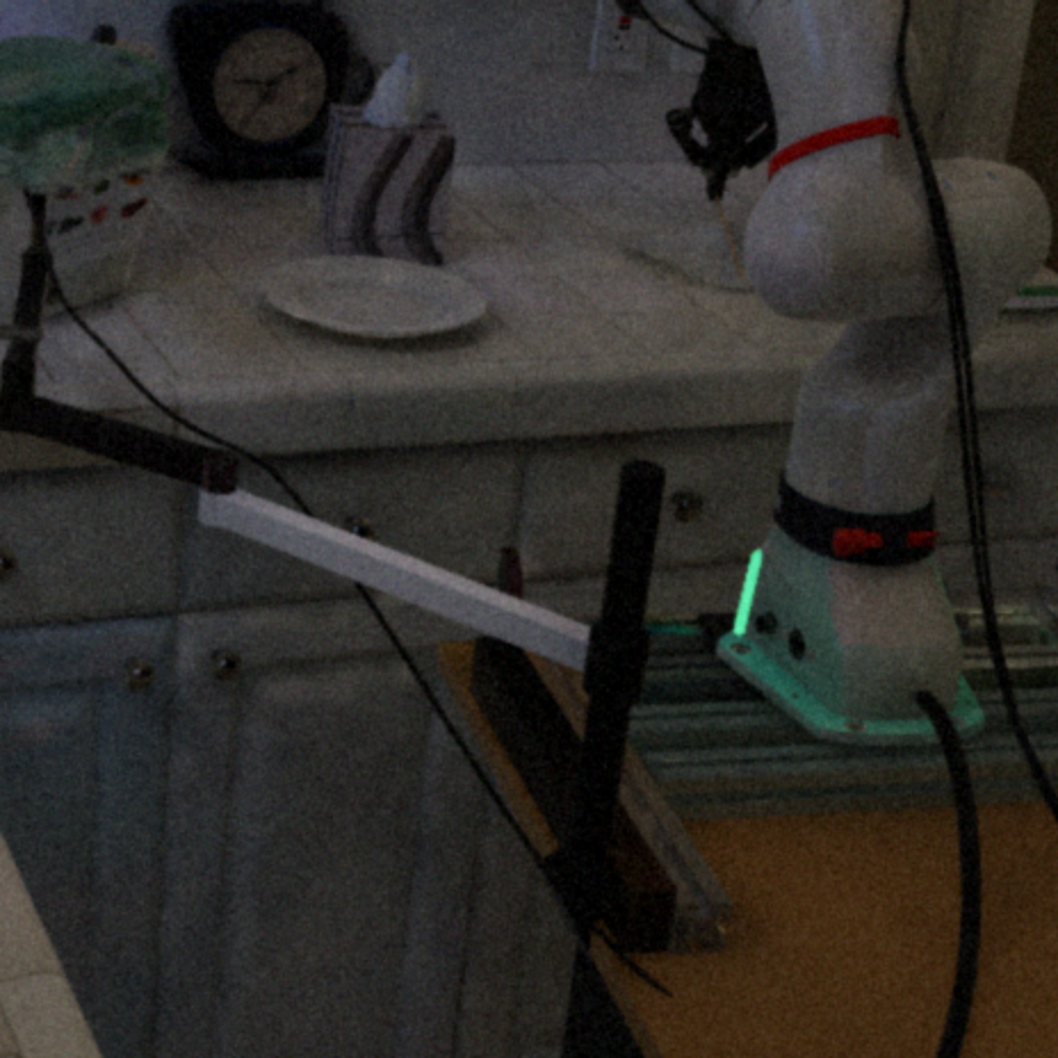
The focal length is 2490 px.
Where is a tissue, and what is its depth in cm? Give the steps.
Position in the image: (395, 99)
Opposite edges: (376, 82), (426, 105)
Apparent span = √((426 − 376)² + (105 − 82)²) = 55 px
Real span ≈ 5.5 cm
Depth = focal length × real span / apparent span = 2490 × 5.5 / 55 = 249.0 cm
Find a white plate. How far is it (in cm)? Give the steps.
Position in the image: (338, 283)
Opposite edges: (264, 296), (482, 296)
Apparent span = 482 − 264 = 218 px
Real span ≈ 20.9 cm
Depth = focal length × real span / apparent span = 2490 × 20.9 / 218 = 238.7 cm
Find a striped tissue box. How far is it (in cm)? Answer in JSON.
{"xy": [381, 217], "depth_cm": 243.5}
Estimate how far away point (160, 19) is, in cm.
259.5
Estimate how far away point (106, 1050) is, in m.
2.373
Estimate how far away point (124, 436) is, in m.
1.747
